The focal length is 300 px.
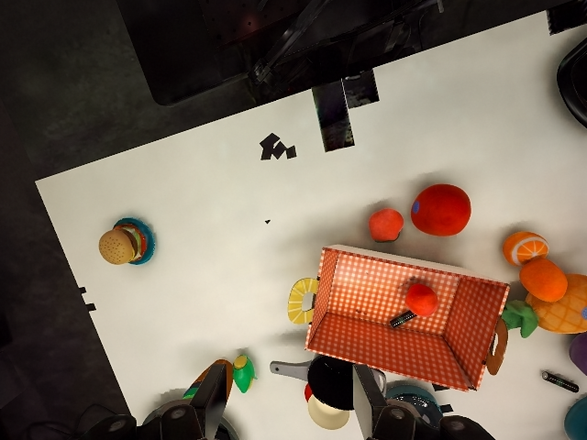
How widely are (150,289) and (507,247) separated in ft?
2.193

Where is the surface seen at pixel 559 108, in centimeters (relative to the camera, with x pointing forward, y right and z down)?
(43.8, 38.9, -16.3)

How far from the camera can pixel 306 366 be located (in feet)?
1.728

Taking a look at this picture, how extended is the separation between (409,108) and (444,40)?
0.866 metres

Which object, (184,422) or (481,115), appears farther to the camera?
(481,115)

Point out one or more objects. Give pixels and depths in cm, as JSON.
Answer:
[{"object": "toy hamburger", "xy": [123, 250], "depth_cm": 55.2}, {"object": "red tomato plush", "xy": [436, 211], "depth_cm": 43.1}, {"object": "red strawberry plush", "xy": [382, 226], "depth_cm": 47.7}, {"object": "red checkered box", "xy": [345, 304], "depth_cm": 55.3}]

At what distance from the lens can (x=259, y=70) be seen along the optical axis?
424 mm

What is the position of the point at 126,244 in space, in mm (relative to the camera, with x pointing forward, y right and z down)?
(554, -309, 45)

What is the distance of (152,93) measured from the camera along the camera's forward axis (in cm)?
50.4

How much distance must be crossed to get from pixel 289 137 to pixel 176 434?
472mm

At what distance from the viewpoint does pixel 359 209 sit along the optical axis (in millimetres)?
522

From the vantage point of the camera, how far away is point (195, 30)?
1.539 feet

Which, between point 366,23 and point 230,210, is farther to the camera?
point 230,210

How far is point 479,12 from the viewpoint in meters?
1.058

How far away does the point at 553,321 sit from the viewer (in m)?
0.439

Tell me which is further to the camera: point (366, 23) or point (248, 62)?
point (248, 62)

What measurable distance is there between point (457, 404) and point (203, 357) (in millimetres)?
515

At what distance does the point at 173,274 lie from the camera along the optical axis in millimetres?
619
